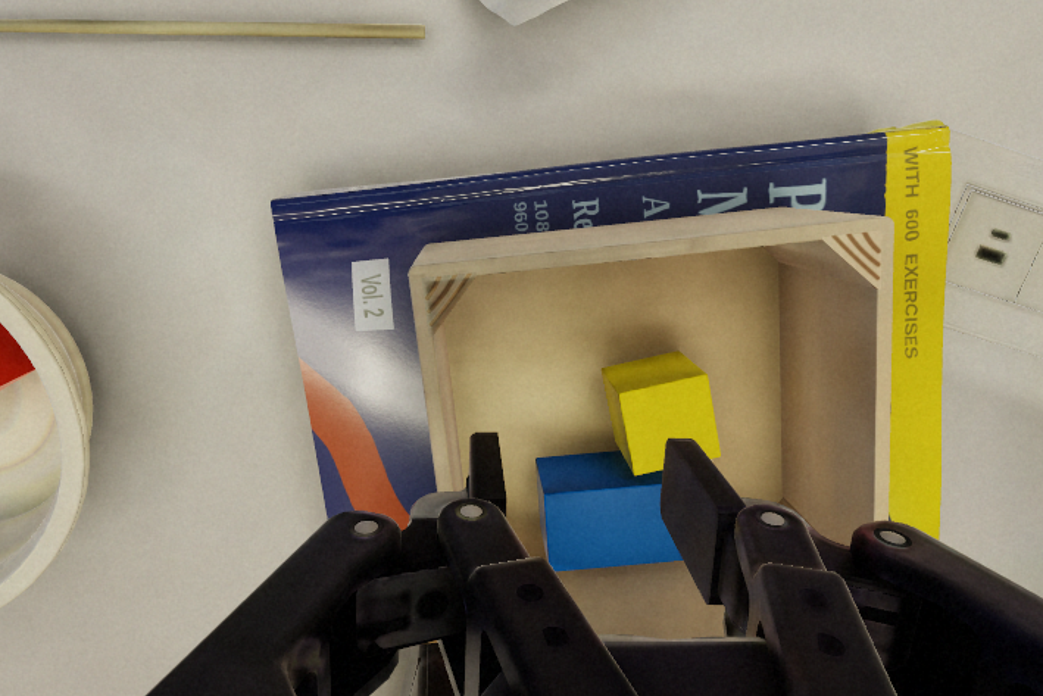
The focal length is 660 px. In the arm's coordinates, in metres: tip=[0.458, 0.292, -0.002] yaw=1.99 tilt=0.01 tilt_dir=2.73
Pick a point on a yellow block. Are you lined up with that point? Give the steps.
Yellow block: at (642, 396)
Spot straight below the gripper: (541, 374)
Gap right in the picture ≈ 0.029 m
Gap up in the picture ≈ 0.002 m
Picture right, in the arm's axes = (cos(yaw), sin(yaw)) = (cos(1.99), sin(1.99)) = (-0.407, 0.913)
Picture up, in the arm's axes = (-sin(yaw), cos(yaw)) = (-0.913, -0.407)
Move = gap right × picture right + gap up × picture up = 0.029 × (-0.407, 0.913) + 0.002 × (-0.913, -0.407) = (-0.014, 0.026) m
Target = tip + move = (0.458, 0.292) + (-0.014, 0.026) = (0.444, 0.318) m
Length of the move = √((-0.014)² + 0.026²) = 0.030 m
Lined up (within 0.02 m)? 0.030 ≥ 0.02, so no
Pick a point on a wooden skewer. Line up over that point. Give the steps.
Wooden skewer: at (333, 31)
Spot straight below the gripper: (541, 374)
Gap right in the picture ≈ -0.082 m
Gap up in the picture ≈ 0.124 m
Picture right, in the arm's axes = (cos(yaw), sin(yaw)) = (cos(1.99), sin(1.99)) = (-0.407, 0.913)
Picture up, in the arm's axes = (-sin(yaw), cos(yaw)) = (-0.913, -0.407)
Move = gap right × picture right + gap up × picture up = -0.082 × (-0.407, 0.913) + 0.124 × (-0.913, -0.407) = (-0.080, -0.125) m
Target = tip + move = (0.458, 0.292) + (-0.080, -0.125) = (0.378, 0.167) m
Length of the move = √((-0.080)² + (-0.125)²) = 0.148 m
Lined up before the move (within 0.02 m)? 0.148 ≥ 0.02, so no
